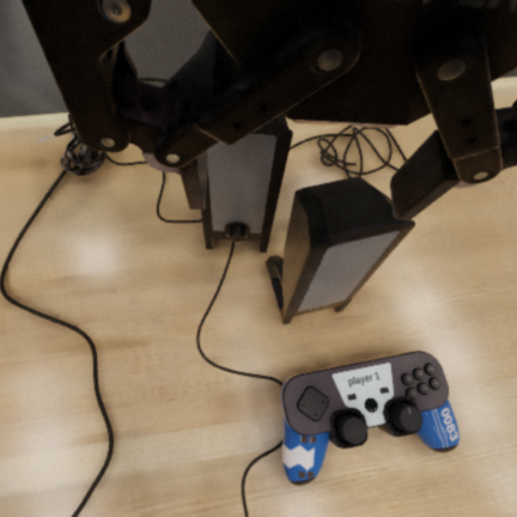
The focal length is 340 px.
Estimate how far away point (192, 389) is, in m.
0.317
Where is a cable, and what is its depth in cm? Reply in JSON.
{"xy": [324, 154], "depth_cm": 38.4}
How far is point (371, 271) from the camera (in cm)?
25.2
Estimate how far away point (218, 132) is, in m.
0.089
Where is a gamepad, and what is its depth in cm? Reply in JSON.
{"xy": [397, 387], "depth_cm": 28.6}
